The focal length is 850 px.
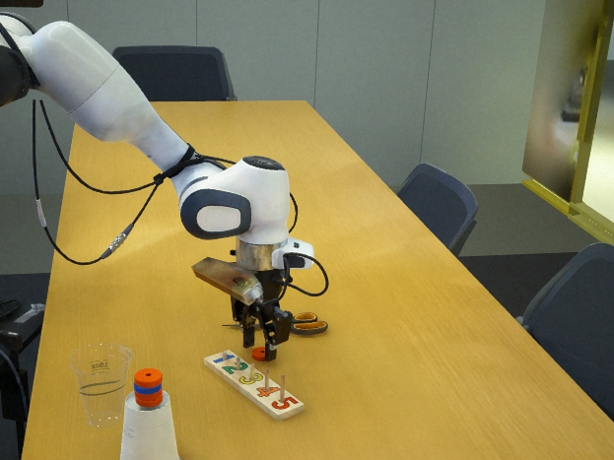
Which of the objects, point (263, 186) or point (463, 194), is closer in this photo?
point (263, 186)

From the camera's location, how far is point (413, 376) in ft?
4.78

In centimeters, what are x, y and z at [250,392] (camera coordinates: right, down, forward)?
(-9.0, 26.2, 136.4)

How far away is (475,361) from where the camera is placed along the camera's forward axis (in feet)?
4.97

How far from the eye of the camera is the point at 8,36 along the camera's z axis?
3.900 ft

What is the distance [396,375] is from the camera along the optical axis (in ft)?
4.79

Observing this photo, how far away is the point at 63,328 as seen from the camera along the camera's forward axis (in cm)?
156.7

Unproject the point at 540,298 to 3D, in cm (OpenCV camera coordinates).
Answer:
(45.7, 13.5, 165.8)

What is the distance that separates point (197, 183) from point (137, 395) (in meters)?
0.37

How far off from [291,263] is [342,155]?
1393mm

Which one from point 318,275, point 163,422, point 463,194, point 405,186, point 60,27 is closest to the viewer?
point 163,422

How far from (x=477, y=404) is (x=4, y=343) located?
2.790ft

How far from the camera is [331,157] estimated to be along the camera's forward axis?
272.4 cm

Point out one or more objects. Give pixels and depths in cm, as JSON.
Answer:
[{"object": "clear plastic cup", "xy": [110, 360], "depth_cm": 130.1}, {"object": "white paper cup", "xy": [154, 432], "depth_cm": 114.0}, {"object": "wooden number peg board", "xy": [276, 394], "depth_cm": 136.2}, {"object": "orange ring", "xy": [145, 381], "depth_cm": 112.4}]

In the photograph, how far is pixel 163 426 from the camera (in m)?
1.15

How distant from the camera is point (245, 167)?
1.34 m

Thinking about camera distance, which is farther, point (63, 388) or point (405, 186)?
point (405, 186)

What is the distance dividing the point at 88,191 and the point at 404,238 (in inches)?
34.38
